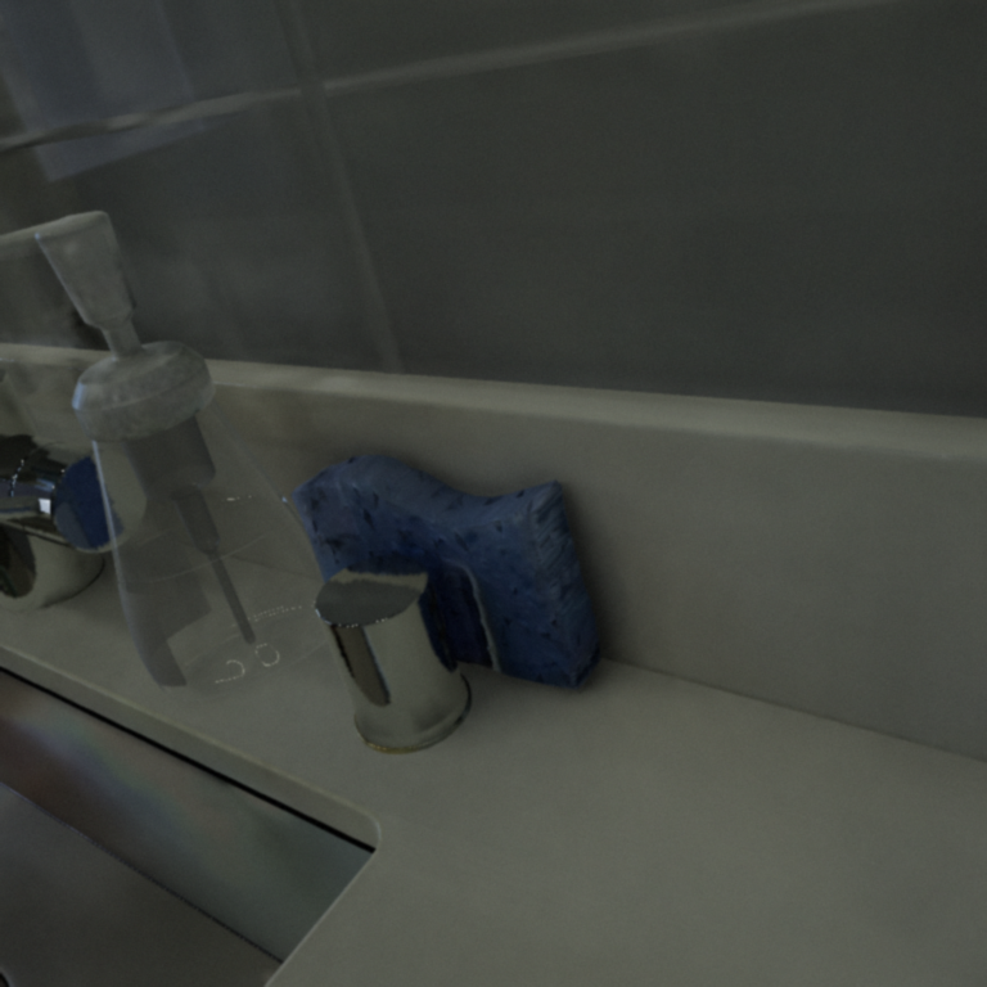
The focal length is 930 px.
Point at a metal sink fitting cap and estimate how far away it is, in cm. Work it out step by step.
Position in the image: (405, 641)
Edge pixels: (363, 560), (426, 749)
Span in pixels = sqrt((426 - 363)^2 + (749 - 560)^2) = 199 px
Real span: about 6.9 cm
Distance from the camera = focal length * real span / span in pixels = 930 * 6.9 / 199 = 32.2 cm
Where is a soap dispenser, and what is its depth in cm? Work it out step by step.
Position in the image: (186, 524)
Edge pixels: (91, 212), (255, 682)
Span in pixels = sqrt((255 - 91)^2 + (682 - 212)^2) = 498 px
Real span: about 18.1 cm
Distance from the camera = focal length * real span / span in pixels = 930 * 18.1 / 498 = 33.8 cm
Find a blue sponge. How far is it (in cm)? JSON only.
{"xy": [506, 613], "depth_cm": 32.5}
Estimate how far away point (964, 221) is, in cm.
21.2
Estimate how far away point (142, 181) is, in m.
0.374
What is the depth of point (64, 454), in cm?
39.4
